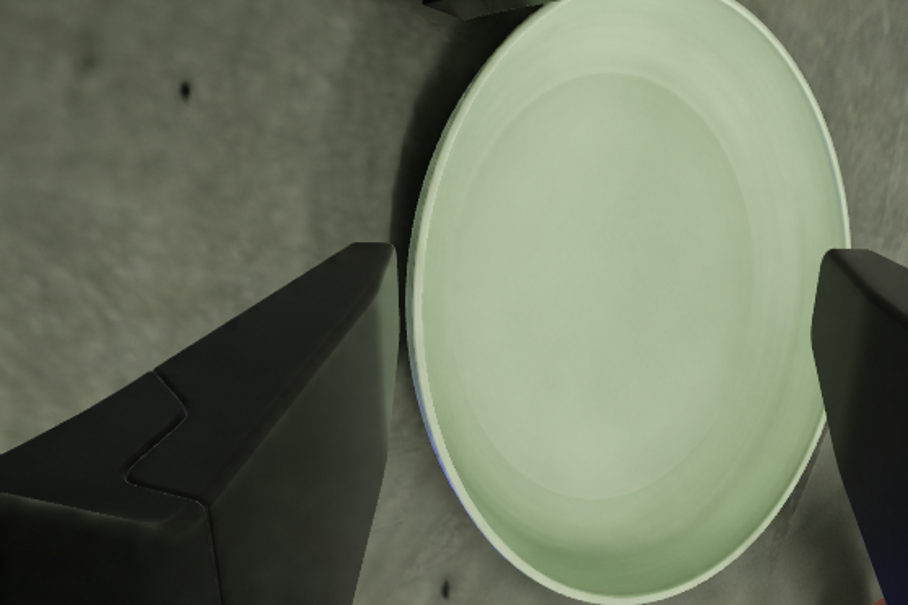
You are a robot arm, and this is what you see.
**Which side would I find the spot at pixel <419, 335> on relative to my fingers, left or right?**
left

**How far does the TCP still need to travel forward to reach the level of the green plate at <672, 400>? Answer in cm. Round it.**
approx. 23 cm

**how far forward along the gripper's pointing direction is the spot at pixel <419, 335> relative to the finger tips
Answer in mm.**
approx. 158 mm

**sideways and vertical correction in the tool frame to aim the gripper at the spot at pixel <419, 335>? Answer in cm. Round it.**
left 3 cm, down 10 cm

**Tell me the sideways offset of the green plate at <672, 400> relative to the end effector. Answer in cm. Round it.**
right 4 cm

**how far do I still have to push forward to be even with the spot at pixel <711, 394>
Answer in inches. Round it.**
approx. 10 in

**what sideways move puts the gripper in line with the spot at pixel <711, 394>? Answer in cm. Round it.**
right 6 cm

